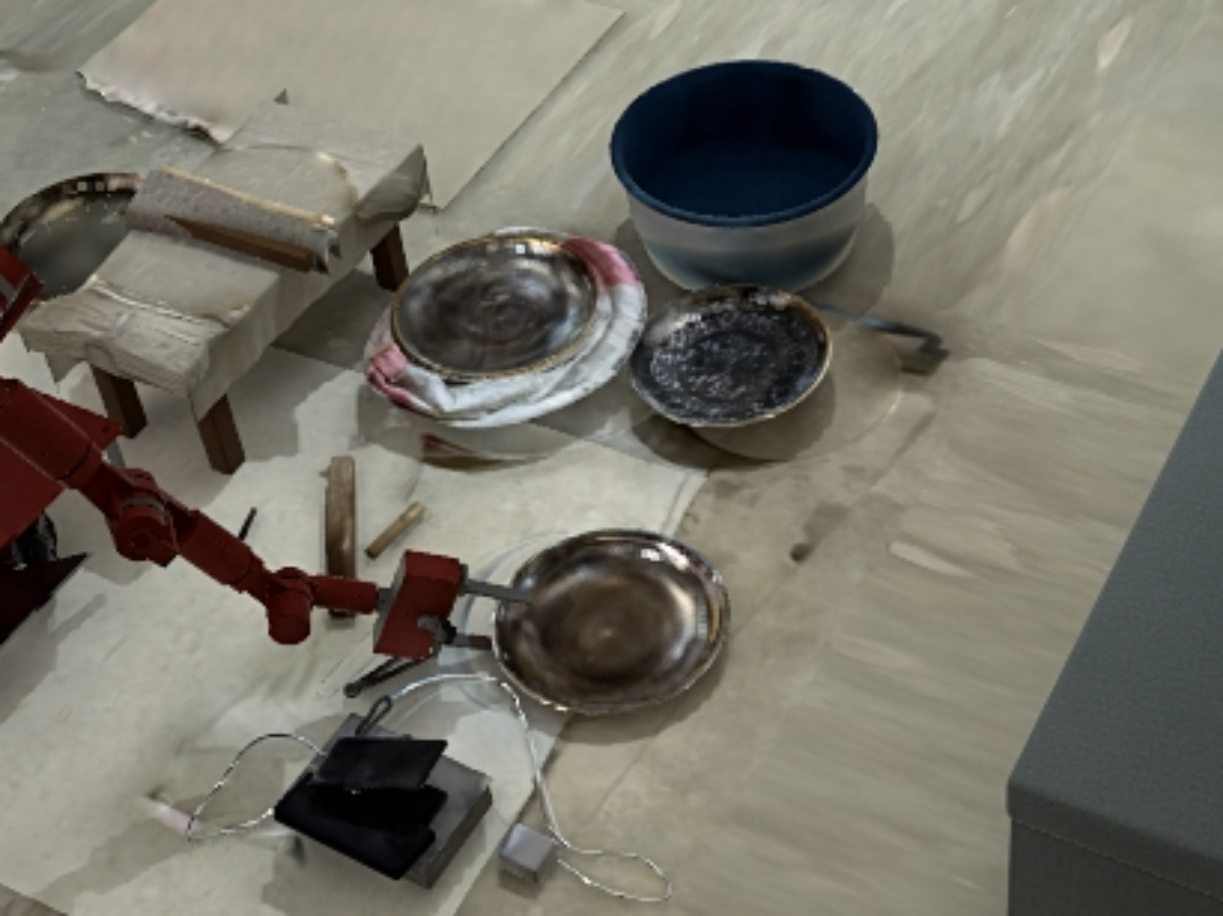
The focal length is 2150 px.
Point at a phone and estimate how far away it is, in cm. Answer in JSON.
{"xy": [344, 768], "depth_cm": 265.5}
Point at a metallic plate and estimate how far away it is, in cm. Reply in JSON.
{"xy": [493, 284], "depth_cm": 338.0}
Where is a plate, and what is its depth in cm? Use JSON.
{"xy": [601, 651], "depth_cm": 290.6}
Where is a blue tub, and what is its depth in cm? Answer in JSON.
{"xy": [774, 147], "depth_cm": 362.9}
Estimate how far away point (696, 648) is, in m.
2.88
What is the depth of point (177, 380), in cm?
300.4
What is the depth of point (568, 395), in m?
3.18
